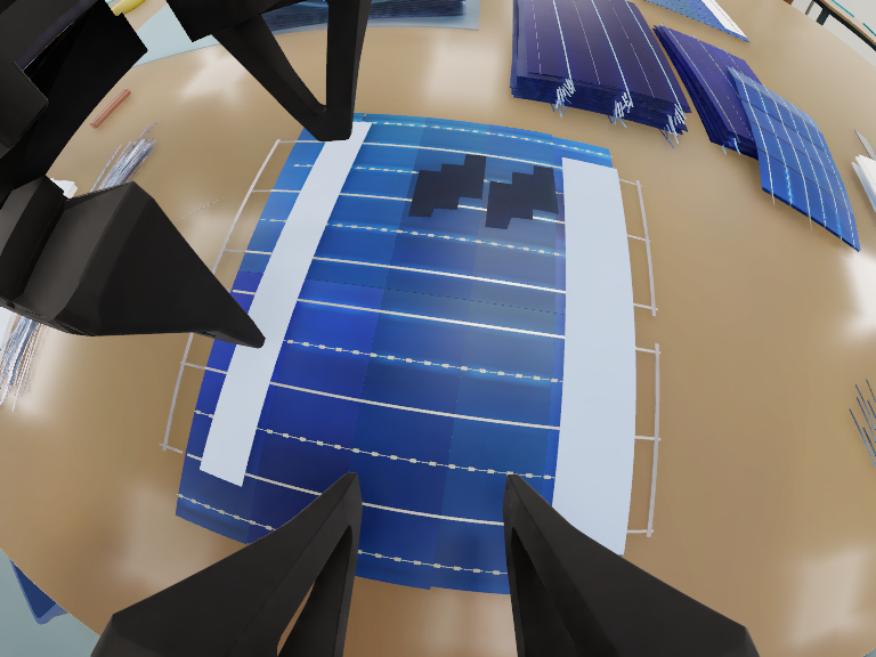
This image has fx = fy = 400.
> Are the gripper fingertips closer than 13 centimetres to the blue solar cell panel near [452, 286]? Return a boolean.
True
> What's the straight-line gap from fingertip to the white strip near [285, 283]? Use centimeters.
10.4 centimetres.
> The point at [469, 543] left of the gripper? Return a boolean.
False
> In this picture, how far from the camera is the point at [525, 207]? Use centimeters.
17.2 centimetres.
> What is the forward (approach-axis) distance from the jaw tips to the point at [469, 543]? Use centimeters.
0.7 centimetres.
